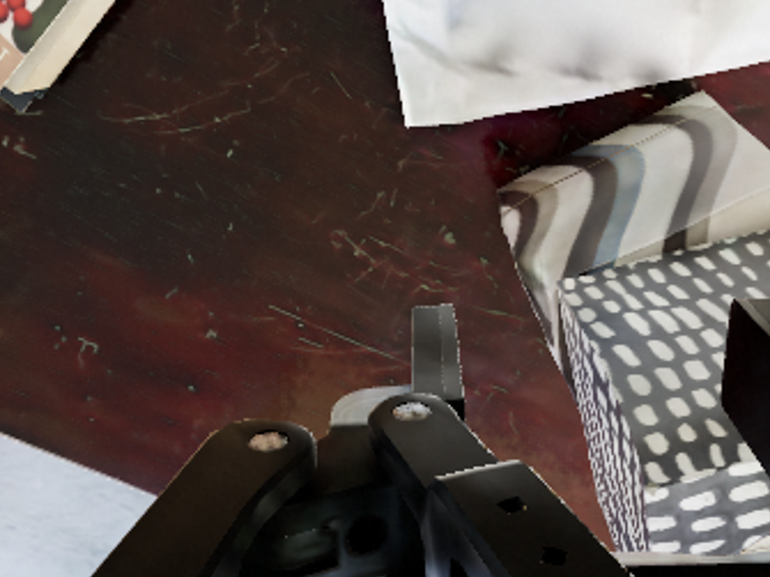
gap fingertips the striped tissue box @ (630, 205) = 0.233 m
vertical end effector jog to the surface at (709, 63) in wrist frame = up by 0.007 m
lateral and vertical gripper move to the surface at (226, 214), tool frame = left by 0.125 m, then down by 0.070 m
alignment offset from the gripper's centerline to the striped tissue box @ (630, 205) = right by 0.062 m, then down by 0.038 m
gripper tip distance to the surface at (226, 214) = 0.350 m
